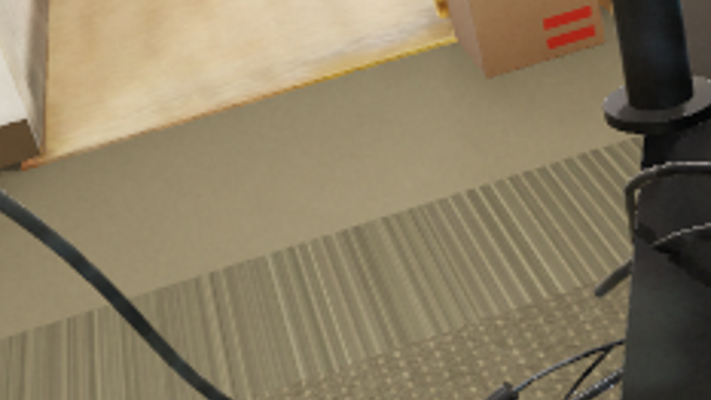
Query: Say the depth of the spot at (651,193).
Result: 65 cm
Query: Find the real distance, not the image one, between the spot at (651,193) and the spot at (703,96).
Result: 9 cm
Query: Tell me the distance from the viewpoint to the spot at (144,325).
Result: 52 cm
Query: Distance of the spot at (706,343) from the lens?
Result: 54 cm
